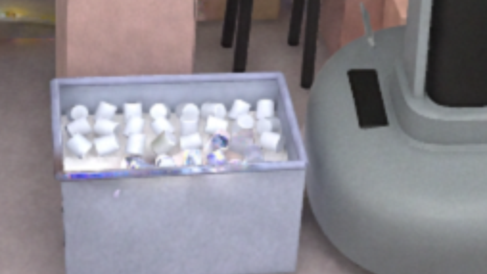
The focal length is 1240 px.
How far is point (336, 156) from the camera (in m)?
2.375
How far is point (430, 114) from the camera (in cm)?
235.5
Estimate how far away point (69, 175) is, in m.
2.152
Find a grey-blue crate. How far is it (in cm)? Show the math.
Location: (158, 219)
Opposite edges: (61, 182), (306, 167)
Apparent span = √((306 - 61)² + (182 - 167)²) = 245 px
Physical span ≈ 43.3 cm
Depth = focal length × physical span / apparent span = 1240 × 43.3 / 245 = 219.2 cm
